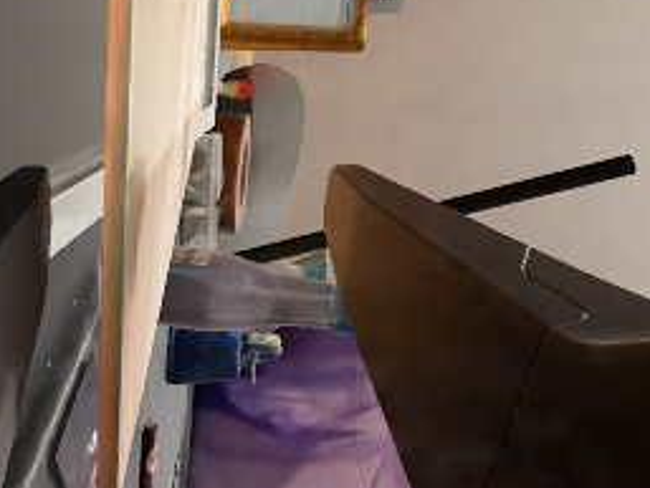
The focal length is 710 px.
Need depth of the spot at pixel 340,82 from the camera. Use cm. 138.5 cm
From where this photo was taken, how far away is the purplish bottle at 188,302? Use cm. 42.4 cm
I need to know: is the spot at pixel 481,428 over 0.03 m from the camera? yes
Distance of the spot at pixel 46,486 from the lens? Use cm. 35.5 cm
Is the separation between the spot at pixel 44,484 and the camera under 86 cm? yes
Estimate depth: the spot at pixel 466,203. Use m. 0.791 m
